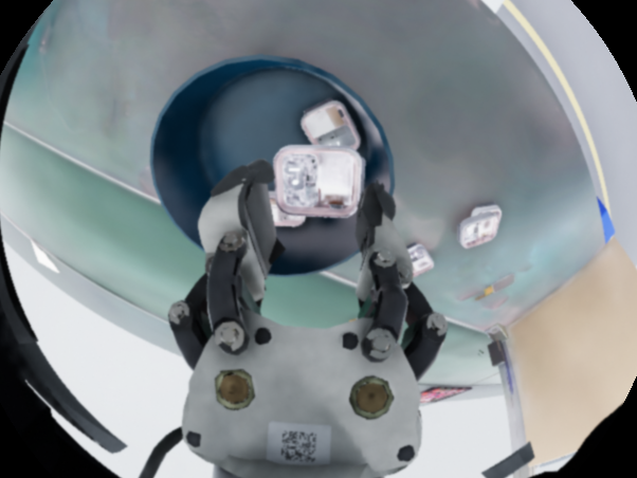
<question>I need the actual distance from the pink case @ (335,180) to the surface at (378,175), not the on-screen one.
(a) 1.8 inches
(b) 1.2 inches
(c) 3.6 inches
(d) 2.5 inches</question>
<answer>d</answer>
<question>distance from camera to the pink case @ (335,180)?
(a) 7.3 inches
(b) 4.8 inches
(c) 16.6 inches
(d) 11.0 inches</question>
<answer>b</answer>
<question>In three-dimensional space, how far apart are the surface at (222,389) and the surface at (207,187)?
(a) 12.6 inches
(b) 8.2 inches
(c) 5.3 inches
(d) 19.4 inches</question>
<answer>b</answer>
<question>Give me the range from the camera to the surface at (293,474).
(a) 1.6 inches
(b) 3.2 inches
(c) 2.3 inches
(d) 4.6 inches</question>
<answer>a</answer>
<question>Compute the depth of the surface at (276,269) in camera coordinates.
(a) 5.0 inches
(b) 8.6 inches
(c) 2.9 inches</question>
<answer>b</answer>
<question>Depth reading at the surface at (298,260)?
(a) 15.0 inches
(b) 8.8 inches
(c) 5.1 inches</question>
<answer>b</answer>
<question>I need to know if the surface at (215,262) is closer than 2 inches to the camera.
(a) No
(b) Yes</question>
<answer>a</answer>
